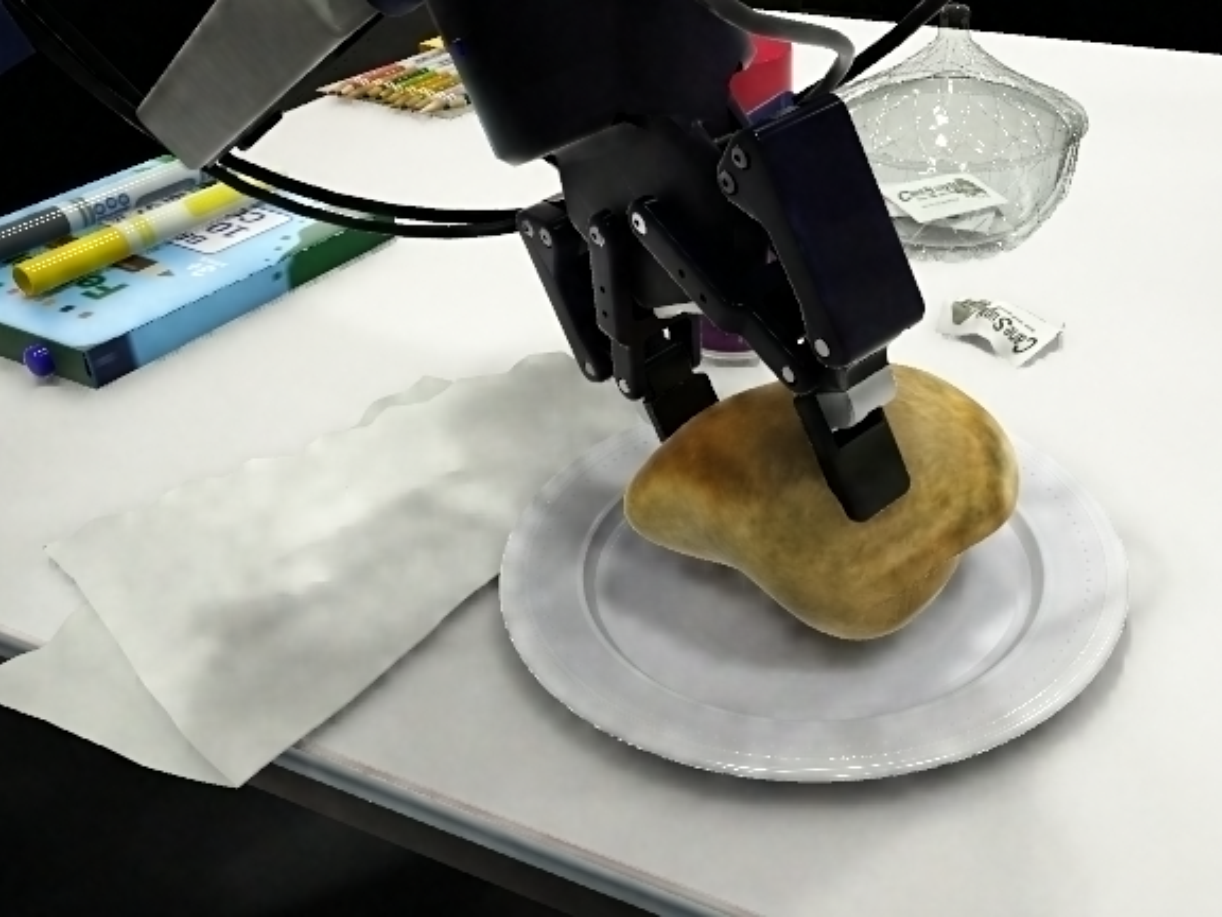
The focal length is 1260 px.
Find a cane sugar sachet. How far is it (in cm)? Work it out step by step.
Position in the image: (989, 319)
Endpoints: (939, 307), (1043, 346)
Size in pixels = √((1043 − 939)² + (346 − 307)²) = 111 px
Real size ≈ 4.8 cm
Distance from the camera = focal length × real size / size in pixels = 1260 × 4.8 / 111 = 54.5 cm
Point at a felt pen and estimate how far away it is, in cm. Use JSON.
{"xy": [136, 192], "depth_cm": 60.2}
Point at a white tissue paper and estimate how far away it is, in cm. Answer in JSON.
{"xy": [351, 533], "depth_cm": 41.0}
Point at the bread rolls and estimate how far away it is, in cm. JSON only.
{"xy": [766, 491], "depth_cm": 32.8}
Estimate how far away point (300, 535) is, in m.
0.410
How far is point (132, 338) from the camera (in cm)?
50.8
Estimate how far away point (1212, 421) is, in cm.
46.6
